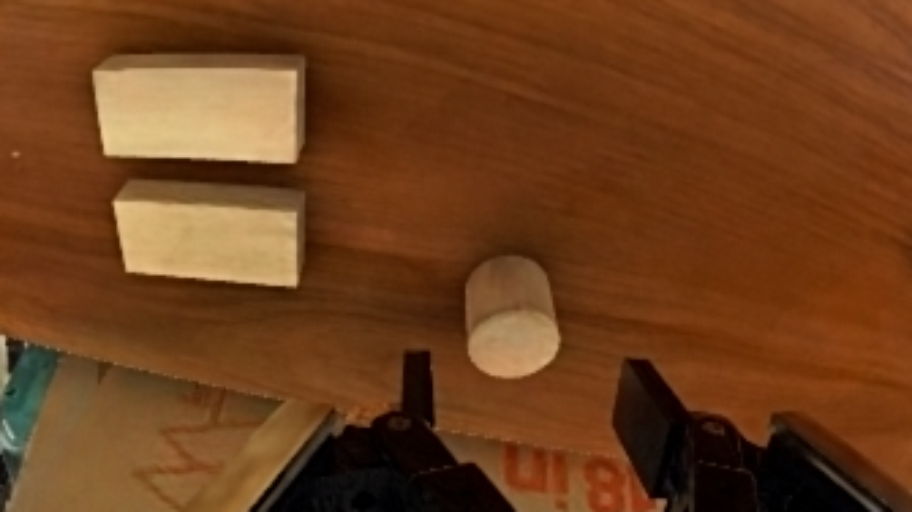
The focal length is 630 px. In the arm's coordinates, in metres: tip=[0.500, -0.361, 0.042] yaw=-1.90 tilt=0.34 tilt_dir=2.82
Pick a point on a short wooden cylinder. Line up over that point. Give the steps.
Short wooden cylinder: pixel (518, 303)
Spot straight below the gripper: (515, 325)
Offset right in the image ≈ 0.001 m
Offset up in the image ≈ 0.006 m
Image right, in the arm's axes = (cos(yaw), sin(yaw)) = (cos(-1.90), sin(-1.90)) = (-0.323, -0.946)
Image up, in the arm's axes = (-sin(yaw), cos(yaw)) = (0.946, -0.323)
Move = offset right · image right + offset up · image up = 0.001 · (-0.323, -0.946) + 0.006 · (0.946, -0.323) = (0.005, -0.003) m
Goal = tip + move = (0.500, -0.361) + (0.005, -0.003) = (0.505, -0.364) m
Distance to move = √(0.005² + (-0.003)²) = 0.006 m
Already lined up (within 0.02 m)? 0.006 < 0.02, so yes
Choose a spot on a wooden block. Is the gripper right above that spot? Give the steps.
Wooden block: pixel (251, 93)
Spot straight below the gripper: (515, 325)
Offset right in the image ≈ -0.076 m
Offset up in the image ≈ 0.066 m
Image right, in the arm's axes = (cos(yaw), sin(yaw)) = (cos(-1.90), sin(-1.90)) = (-0.323, -0.946)
Image up, in the arm's axes = (-sin(yaw), cos(yaw)) = (0.946, -0.323)
Move = offset right · image right + offset up · image up = -0.076 · (-0.323, -0.946) + 0.066 · (0.946, -0.323) = (0.087, 0.051) m
Goal = tip + move = (0.500, -0.361) + (0.087, 0.051) = (0.587, -0.310) m
Distance to move = √(0.087² + 0.051²) = 0.101 m
Lined up (within 0.02 m)? 0.101 ≥ 0.02, so no
